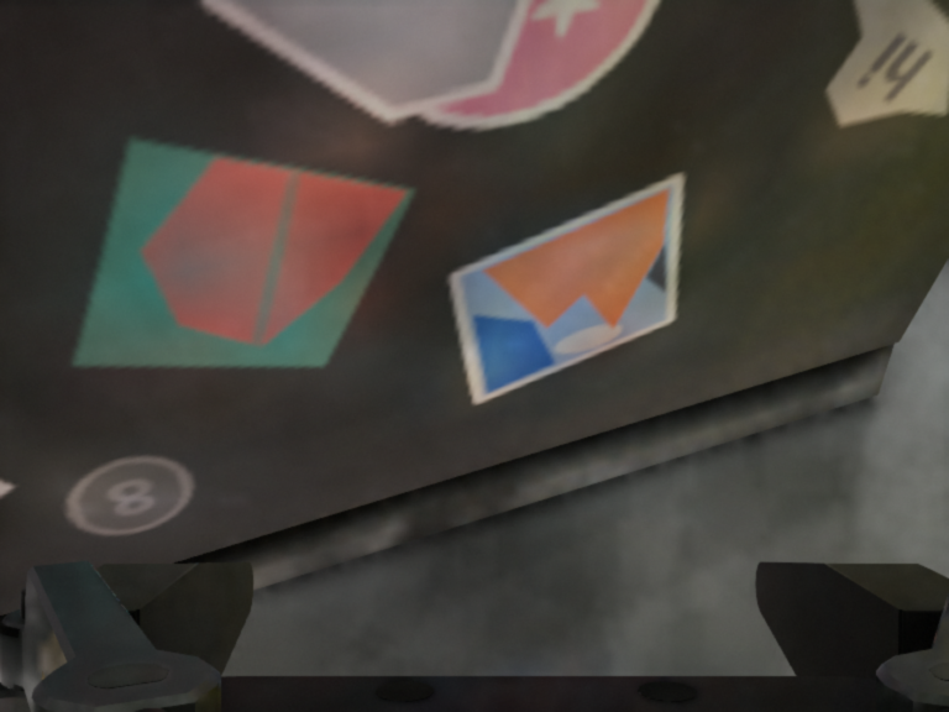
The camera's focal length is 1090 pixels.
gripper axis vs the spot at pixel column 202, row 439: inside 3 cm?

no

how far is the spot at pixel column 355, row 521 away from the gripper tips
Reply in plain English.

Straight-line range from the fingertips to the spot at pixel column 355, row 521: 6.2 cm.

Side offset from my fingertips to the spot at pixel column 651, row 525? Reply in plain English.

Lining my fingers up with the spot at pixel column 651, row 525 takes a sideways move of 3.6 cm right.

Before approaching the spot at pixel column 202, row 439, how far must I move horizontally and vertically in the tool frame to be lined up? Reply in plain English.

The alignment correction needed for the spot at pixel column 202, row 439 in the gripper frame is 5.2 cm left and 2.0 cm up.

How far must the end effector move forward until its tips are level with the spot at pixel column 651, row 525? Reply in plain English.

The gripper's remaining advance to be level with the spot at pixel column 651, row 525 is 7.1 cm.

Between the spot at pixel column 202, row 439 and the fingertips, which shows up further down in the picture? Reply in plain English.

In the picture, the fingertips appear further down.

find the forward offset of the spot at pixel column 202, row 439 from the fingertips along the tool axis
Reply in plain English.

In the pointing direction, the distance still to close between the jaws and the spot at pixel column 202, row 439 is 1.3 cm.

